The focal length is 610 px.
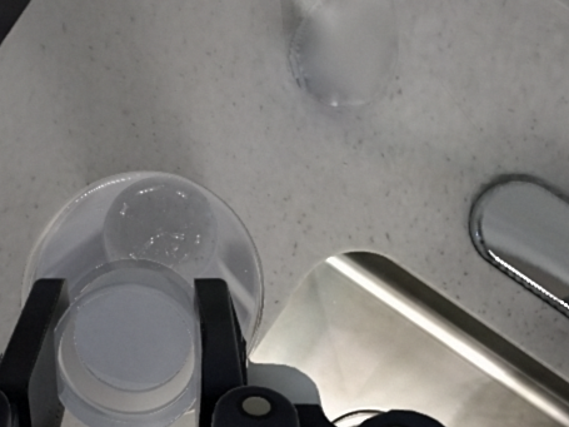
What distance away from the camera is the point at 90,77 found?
1.248ft

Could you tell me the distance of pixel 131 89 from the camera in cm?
38.6

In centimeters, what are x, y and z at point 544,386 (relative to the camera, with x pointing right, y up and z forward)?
(22.3, -15.2, 60.5)

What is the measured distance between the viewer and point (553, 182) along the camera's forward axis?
17.37 inches

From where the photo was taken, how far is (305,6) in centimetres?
40.3

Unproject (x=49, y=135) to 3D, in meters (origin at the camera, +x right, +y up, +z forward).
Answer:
(-0.155, 0.051, 0.378)

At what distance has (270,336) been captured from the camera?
0.566 metres

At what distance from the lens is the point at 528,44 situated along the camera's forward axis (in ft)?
1.416

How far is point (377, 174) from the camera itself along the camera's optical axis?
0.419 m

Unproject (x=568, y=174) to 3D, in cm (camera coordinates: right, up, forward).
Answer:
(18.0, 2.7, 44.3)

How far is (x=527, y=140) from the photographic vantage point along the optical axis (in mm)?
436

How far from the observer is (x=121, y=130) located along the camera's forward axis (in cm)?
38.7
